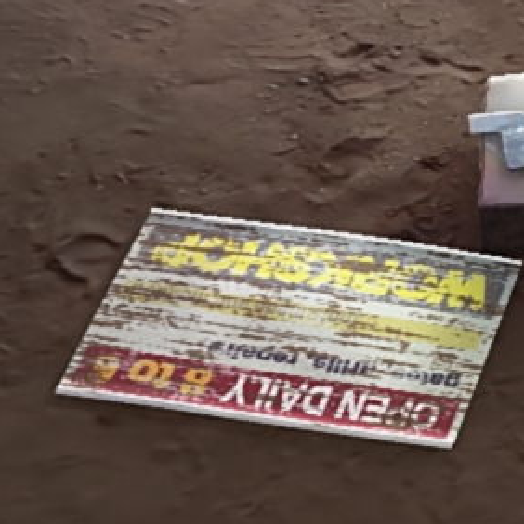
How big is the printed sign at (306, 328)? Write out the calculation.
Real size ~ 45.4 cm
Edges: (104, 299), (488, 354)
Size in the image = sqrt((488 - 104)**2 + (354 - 299)**2) = 388 px
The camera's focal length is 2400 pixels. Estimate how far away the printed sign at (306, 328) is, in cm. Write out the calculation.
Distance = focal length * real size / size in the image = 2400 * 45.4 / 388 = 280.8 cm
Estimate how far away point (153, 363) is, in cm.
264.7
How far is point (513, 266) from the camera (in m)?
2.734
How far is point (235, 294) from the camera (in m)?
2.721
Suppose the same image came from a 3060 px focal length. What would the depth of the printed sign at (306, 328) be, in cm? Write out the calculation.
Distance = focal length * real size / size in the image = 3060 * 45.4 / 388 = 358.1 cm
